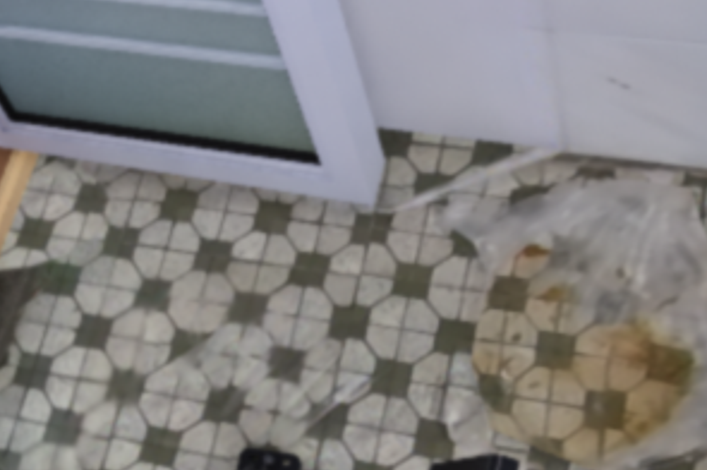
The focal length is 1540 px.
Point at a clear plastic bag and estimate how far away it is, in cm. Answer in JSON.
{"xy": [602, 358], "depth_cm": 170.0}
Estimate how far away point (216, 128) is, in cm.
187.8
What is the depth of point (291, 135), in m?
1.83
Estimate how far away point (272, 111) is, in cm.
179.9
